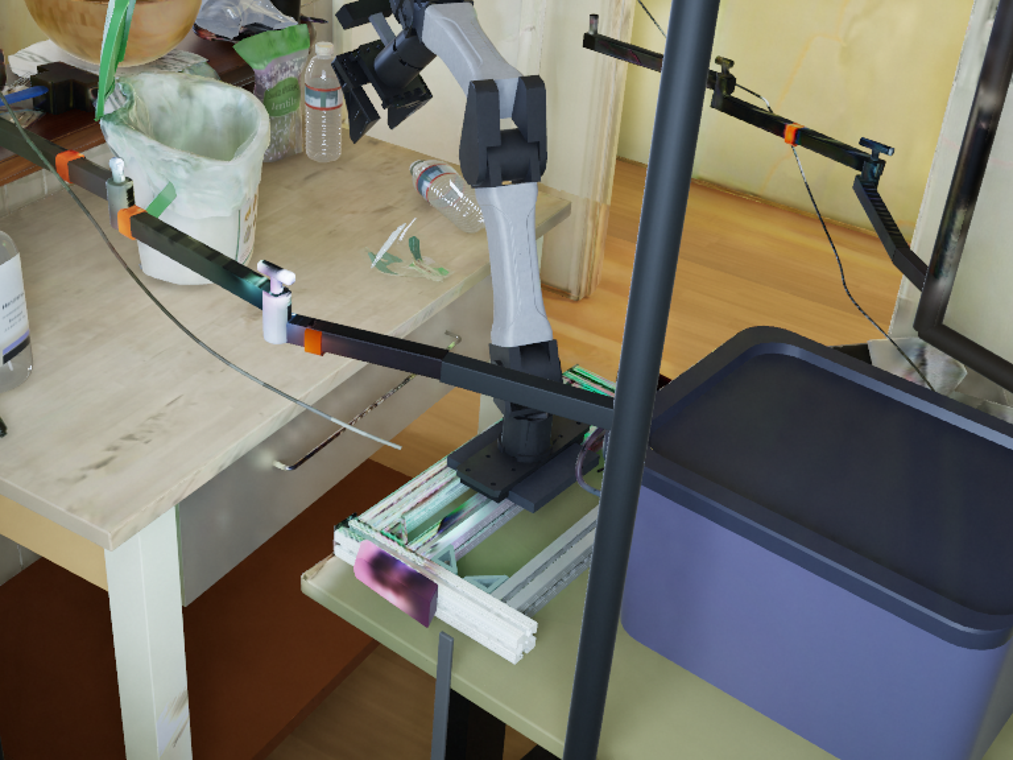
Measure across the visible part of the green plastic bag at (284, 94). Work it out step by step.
Physical size: about 21.7 cm
Edge pixels: (268, 30), (300, 152)
Size in pixels = sqrt((300 - 268)^2 + (152 - 30)^2) = 126 px
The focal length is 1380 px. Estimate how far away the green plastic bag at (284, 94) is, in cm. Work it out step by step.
Distance = focal length * physical size / size in pixels = 1380 * 21.7 / 126 = 237.7 cm
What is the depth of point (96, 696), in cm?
213.0
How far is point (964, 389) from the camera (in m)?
3.305
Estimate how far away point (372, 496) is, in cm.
258.9
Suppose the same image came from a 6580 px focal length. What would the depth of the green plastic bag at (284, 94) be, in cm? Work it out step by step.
Distance = focal length * physical size / size in pixels = 6580 * 21.7 / 126 = 1133.2 cm
